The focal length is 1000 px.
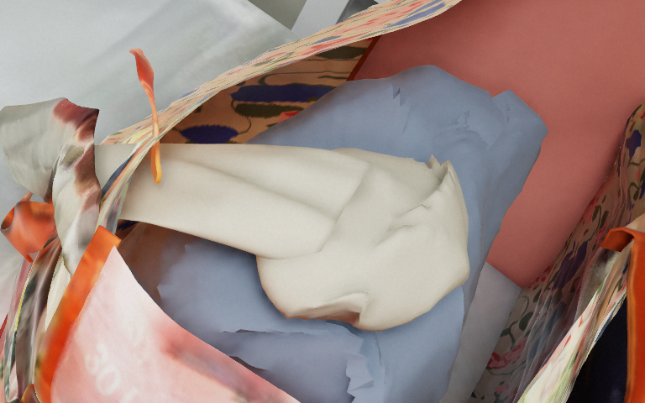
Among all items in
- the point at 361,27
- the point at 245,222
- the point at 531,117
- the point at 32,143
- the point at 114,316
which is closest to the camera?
the point at 114,316

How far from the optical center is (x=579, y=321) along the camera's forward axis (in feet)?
1.332

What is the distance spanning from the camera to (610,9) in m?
0.711

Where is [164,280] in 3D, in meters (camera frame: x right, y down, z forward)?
(-0.082, 0.041, 0.518)

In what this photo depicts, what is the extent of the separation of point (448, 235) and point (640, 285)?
3.61 inches

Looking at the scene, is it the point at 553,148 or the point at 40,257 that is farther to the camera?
the point at 553,148

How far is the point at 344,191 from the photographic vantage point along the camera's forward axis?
48.5cm

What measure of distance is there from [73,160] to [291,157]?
0.346ft

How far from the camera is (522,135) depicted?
27.06 inches

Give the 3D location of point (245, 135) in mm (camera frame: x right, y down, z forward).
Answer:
(-62, -53, 808)

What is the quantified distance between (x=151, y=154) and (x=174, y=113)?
5.0 cm

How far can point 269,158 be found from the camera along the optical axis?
49.1cm

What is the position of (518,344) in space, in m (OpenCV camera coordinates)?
(0.153, 0.112, 0.779)

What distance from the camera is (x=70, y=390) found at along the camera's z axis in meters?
0.415

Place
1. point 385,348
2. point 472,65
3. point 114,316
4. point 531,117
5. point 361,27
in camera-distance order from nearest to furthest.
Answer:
1. point 114,316
2. point 385,348
3. point 361,27
4. point 531,117
5. point 472,65

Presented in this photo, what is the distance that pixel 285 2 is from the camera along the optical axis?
43.91 inches

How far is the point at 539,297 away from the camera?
2.644ft

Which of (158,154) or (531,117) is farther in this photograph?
(531,117)

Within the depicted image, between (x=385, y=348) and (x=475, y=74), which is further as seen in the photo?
(x=475, y=74)

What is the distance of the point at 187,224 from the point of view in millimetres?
454

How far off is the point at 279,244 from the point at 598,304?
145 millimetres

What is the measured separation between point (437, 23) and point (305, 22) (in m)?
0.356

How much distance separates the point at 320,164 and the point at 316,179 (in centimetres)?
1.2
